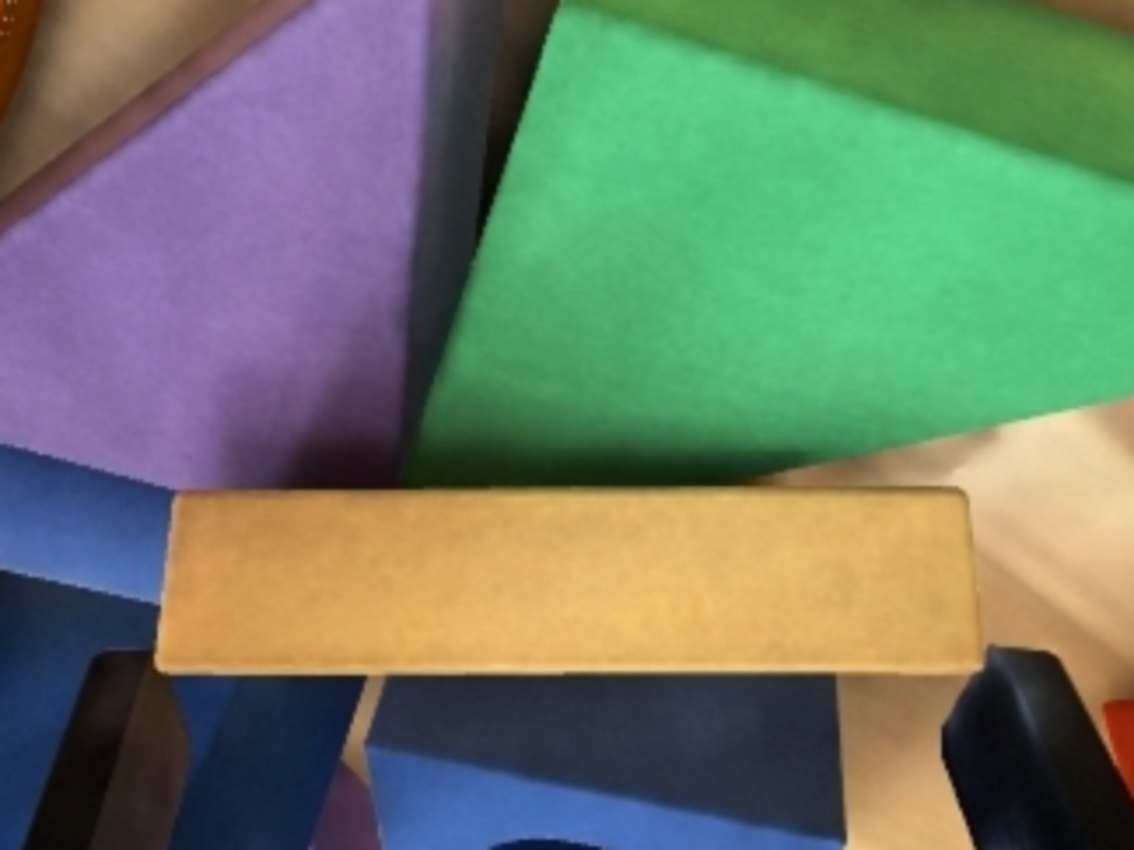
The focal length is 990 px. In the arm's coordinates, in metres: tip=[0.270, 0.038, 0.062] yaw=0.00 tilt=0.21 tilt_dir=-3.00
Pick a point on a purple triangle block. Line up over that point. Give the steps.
Purple triangle block: pixel (183, 299)
Going straight down, the gripper lands at: (600, 383)
Offset right in the picture: about -0.041 m
Offset up in the picture: about 0.038 m
Picture right, in the arm's axes = (cos(yaw), sin(yaw)) = (cos(0.00), sin(0.00)) = (1.000, 0.000)
Picture up, in the arm's axes = (-sin(yaw), cos(yaw)) = (0.000, 1.000)
Move = offset right * picture right + offset up * picture up = -0.041 * (1.000, 0.000) + 0.038 * (0.000, 1.000) = (-0.041, 0.038) m
Goal = tip + move = (0.270, 0.038) + (-0.041, 0.038) = (0.229, 0.076) m
Length of the move = sqrt((-0.041)^2 + 0.038^2) = 0.056 m
Lined up already (within 0.02 m)? 0.056 >= 0.02, so no
